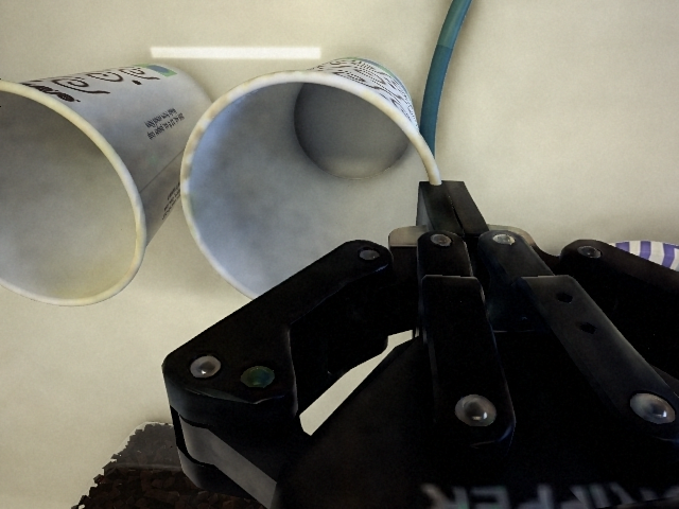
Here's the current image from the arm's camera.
Input: Please give distance of the blue cable at x=425, y=121 from pixel x=668, y=481. I need it in centimeters. Roughly is fine. Format: JSON
Output: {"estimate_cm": 20}
Input: Now determine: pixel x=83, y=121 or the blue cable at x=425, y=121, which is farther from the camera? Format: JSON
Output: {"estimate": "blue cable at x=425, y=121"}
Input: Pixel x=204, y=250 and pixel x=1, y=206: which one is nearer to the camera? Format: JSON
Output: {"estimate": "pixel x=204, y=250"}
